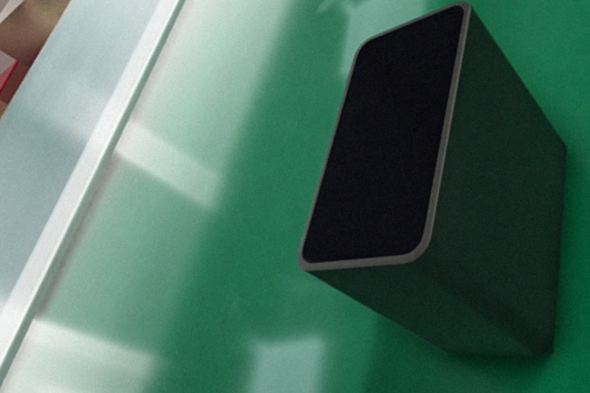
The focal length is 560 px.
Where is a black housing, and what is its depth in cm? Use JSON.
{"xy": [470, 237], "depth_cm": 9.2}
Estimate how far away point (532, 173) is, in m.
0.116
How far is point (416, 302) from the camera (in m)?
0.100
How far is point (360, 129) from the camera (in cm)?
11.7
